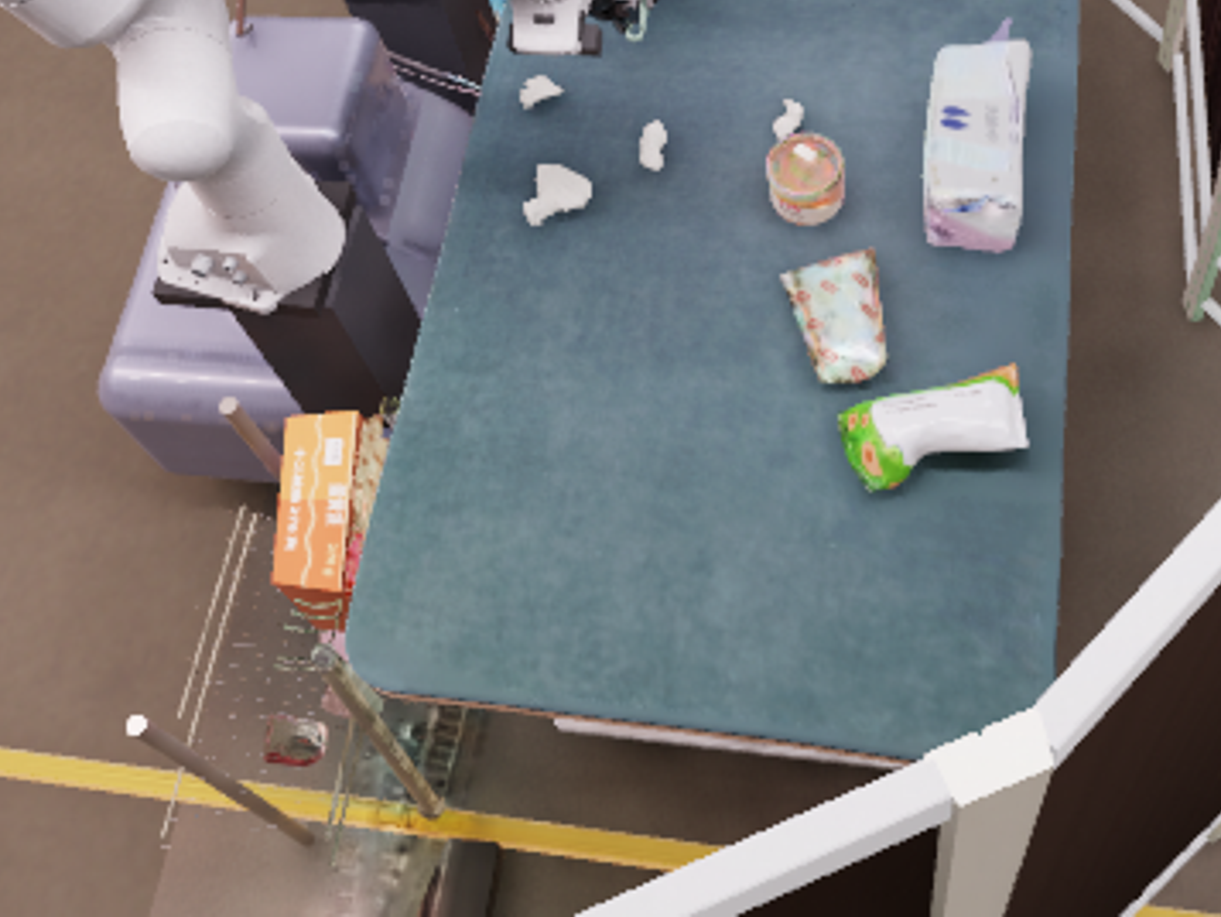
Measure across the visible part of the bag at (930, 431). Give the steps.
Physical span ≈ 18.3 cm
Endpoints: (844, 453), (1022, 408)
Span in the image = sqrt((1022 - 844)^2 + (453 - 408)^2) = 184 px
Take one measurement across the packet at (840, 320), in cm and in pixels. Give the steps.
Physical span ≈ 8.7 cm
Endpoints: (804, 333), (882, 307)
Span in the image = sqrt((882 - 804)^2 + (333 - 307)^2) = 82 px
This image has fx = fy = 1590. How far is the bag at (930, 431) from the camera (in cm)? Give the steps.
Distance = focal length * physical span / span in the image = 1590 * 18.3 / 184 = 158.1 cm
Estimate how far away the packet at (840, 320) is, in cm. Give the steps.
Distance = focal length * physical span / span in the image = 1590 * 8.7 / 82 = 168.7 cm
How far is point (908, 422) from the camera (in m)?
1.591
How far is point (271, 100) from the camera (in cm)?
196.2
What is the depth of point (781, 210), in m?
1.781
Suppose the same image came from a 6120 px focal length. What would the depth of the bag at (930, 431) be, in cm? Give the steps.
Distance = focal length * physical span / span in the image = 6120 * 18.3 / 184 = 608.7 cm
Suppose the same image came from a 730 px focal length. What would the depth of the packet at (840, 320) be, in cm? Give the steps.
Distance = focal length * physical span / span in the image = 730 * 8.7 / 82 = 77.5 cm
